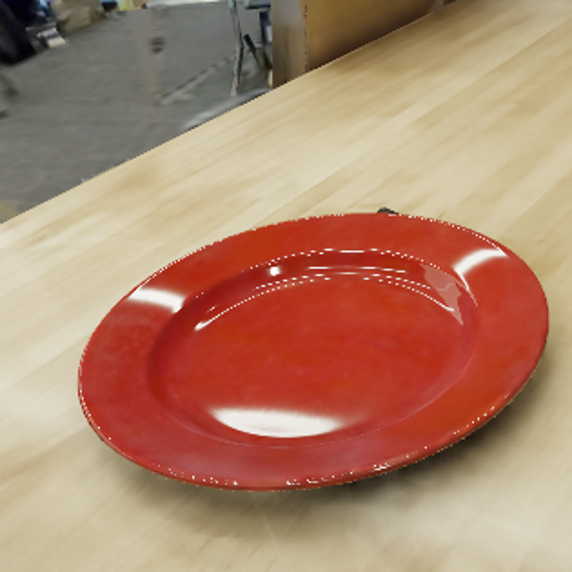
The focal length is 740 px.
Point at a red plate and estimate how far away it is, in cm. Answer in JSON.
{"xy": [235, 378], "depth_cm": 41.2}
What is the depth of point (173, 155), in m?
0.743
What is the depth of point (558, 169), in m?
0.584
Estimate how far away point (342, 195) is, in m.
0.604
